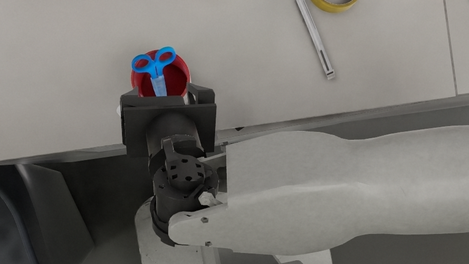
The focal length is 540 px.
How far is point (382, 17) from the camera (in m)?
0.890
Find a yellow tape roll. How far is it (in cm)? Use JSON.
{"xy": [337, 9], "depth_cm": 86.0}
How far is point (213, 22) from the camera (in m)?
0.853
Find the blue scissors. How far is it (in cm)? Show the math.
Location: (159, 63)
Endpoints: (134, 70), (175, 58)
Apparent size = sqrt((175 - 134)**2 + (70 - 58)**2) = 43 px
True size ~ 5.8 cm
Distance from the camera = focal length * true size / apparent size = 540 * 5.8 / 43 = 72.8 cm
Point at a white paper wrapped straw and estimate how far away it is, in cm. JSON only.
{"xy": [311, 23], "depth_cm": 86.5}
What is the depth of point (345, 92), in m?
0.880
